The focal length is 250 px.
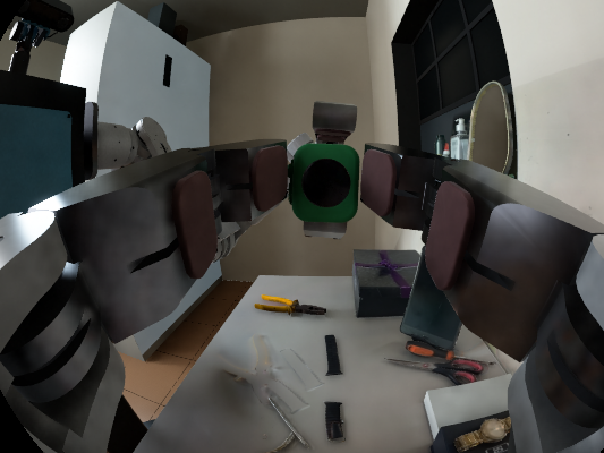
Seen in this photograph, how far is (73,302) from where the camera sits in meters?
0.03

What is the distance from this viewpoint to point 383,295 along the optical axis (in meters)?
0.60

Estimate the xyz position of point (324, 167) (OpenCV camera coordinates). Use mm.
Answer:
(13, -33, 138)

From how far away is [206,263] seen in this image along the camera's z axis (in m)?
0.07

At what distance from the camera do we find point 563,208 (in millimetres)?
35

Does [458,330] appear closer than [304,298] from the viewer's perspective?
Yes

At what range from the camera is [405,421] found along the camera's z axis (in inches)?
11.69

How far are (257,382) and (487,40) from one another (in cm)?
107.4

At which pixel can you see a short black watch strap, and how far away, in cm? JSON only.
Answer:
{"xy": [337, 427], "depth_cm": 30.7}

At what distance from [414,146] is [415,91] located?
1.090 feet

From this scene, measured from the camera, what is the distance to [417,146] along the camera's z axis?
125.8 centimetres

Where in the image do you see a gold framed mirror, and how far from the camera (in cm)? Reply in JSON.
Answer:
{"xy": [491, 121], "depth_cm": 46.0}

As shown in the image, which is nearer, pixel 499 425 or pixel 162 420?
pixel 499 425

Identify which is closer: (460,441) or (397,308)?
(460,441)

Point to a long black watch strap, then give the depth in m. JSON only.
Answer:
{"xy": [330, 345], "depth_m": 0.519}

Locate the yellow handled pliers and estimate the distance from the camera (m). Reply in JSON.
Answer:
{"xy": [300, 308], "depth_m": 0.661}

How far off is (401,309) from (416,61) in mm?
1324

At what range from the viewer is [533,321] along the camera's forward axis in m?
0.04

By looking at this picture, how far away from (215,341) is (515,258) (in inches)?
24.82

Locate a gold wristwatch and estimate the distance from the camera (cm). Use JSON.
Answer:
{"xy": [491, 427], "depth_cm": 18.5}

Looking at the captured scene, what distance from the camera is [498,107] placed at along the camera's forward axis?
427 mm

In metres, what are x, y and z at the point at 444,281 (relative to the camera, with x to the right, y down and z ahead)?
(0.039, 0.016, 0.060)
